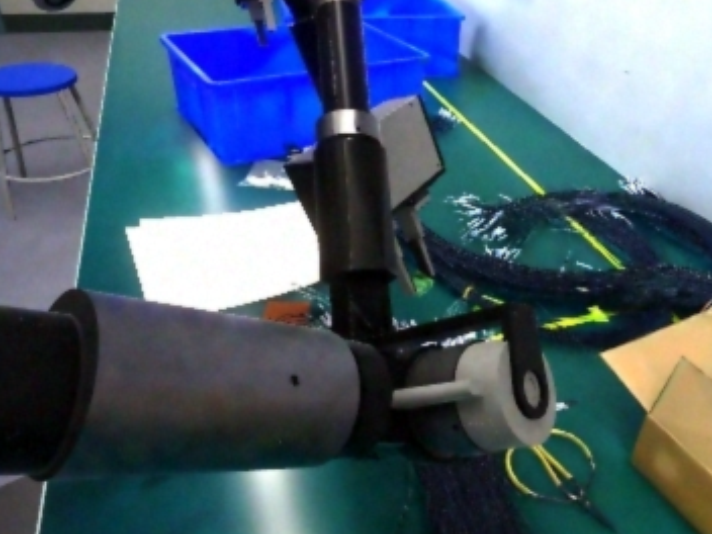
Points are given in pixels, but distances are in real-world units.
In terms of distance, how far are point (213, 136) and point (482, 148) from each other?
1.595 ft

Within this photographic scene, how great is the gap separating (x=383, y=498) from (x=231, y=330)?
1.128 ft

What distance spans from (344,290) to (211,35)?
39.81 inches

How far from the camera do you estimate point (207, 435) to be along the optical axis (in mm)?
235

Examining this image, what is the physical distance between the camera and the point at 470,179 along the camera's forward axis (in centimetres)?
104.3

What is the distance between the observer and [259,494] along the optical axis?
550mm

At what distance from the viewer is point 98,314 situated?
0.219 m

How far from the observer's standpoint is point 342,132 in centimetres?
42.8

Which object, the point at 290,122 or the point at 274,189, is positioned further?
the point at 290,122

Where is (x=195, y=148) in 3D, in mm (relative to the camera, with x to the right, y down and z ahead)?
(-278, -212, 1147)

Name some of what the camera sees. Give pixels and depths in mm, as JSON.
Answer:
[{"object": "open cardboard box", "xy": [688, 365], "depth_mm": 469}, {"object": "yellow handled scissors", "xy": [579, 498], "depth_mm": 517}]

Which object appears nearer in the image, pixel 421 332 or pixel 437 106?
pixel 421 332

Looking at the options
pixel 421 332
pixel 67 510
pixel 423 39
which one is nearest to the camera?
pixel 421 332

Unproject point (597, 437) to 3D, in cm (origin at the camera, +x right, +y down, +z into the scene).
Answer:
(24.1, 17.0, 57.6)

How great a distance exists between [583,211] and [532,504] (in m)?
0.563

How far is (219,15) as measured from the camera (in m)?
1.958

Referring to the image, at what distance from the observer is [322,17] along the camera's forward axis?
18.34 inches

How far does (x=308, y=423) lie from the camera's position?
0.263 meters
